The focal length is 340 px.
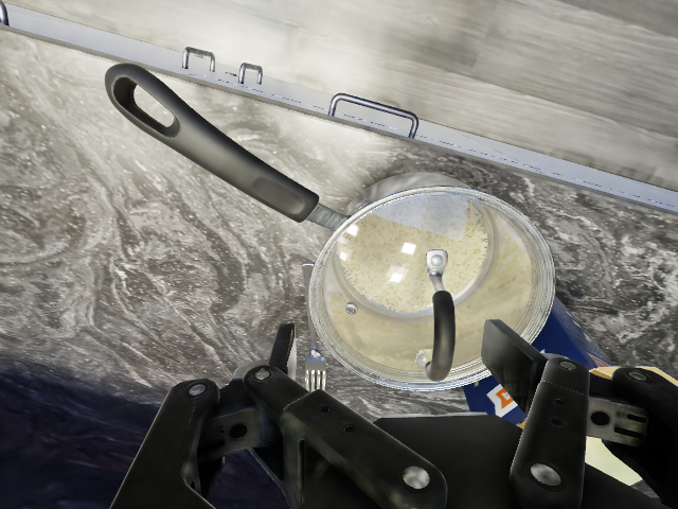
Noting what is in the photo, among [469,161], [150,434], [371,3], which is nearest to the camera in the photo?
[150,434]

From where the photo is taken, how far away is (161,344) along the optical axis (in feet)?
1.358

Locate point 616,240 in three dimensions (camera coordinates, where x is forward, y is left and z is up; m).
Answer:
(0.322, -0.263, 0.014)

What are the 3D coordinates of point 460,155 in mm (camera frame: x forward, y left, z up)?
(300, -107, 88)

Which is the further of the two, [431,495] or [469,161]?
[469,161]

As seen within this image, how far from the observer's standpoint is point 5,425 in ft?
1.651

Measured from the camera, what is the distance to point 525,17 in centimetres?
95.6

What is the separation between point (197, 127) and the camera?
7.15 inches

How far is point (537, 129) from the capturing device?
42.59 inches

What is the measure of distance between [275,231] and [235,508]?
18.78 inches

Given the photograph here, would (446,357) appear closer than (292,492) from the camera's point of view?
No

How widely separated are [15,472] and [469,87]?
1329 mm

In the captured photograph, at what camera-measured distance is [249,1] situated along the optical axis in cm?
97.7

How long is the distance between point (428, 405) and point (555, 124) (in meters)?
1.047

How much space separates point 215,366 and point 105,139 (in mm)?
277

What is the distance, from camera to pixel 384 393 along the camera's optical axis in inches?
16.90

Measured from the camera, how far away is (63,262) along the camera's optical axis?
37.0cm

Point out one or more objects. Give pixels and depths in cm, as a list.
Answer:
- glass lid (428, 301): 23.1 cm
- silver pan (214, 143): 18.5 cm
